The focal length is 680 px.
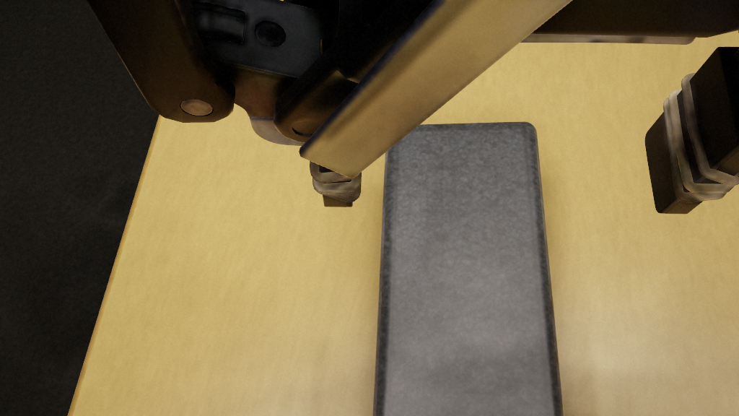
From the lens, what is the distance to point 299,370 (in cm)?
21.9

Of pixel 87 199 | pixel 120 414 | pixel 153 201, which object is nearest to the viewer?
pixel 120 414

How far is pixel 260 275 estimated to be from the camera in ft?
0.784

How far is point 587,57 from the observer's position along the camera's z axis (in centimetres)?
27.6

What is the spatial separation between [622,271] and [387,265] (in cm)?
8.3

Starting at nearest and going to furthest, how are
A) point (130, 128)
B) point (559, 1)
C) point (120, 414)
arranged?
point (559, 1) < point (120, 414) < point (130, 128)

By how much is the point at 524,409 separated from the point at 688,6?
0.116 metres

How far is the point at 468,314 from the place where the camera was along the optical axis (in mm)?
189

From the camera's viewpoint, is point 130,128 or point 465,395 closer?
point 465,395

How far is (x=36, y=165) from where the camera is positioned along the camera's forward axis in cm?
160.6

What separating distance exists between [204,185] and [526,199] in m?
0.125

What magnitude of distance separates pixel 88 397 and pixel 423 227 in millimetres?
123

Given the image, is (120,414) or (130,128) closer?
(120,414)

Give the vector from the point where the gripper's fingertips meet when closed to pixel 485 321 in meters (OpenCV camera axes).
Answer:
(-0.001, 0.037, 0.017)

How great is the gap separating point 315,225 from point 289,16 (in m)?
0.136

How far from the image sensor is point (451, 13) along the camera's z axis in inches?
3.13

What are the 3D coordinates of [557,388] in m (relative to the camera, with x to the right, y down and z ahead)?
(0.049, 0.047, 0.178)

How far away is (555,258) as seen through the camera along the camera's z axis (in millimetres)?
231

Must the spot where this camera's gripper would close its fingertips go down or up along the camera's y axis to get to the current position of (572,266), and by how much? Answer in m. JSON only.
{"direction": "down", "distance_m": 0.025}

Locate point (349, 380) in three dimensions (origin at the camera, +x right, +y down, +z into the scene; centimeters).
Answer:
(-0.6, 5.5, 21.6)

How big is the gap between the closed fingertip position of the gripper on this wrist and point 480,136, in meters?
0.052

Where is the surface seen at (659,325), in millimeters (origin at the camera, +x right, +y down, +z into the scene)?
(92, 37, 215)

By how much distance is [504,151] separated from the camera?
216 mm

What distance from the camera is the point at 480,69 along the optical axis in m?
0.087

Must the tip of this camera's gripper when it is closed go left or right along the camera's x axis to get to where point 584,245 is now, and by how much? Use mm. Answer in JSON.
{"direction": "right", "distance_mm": 41}
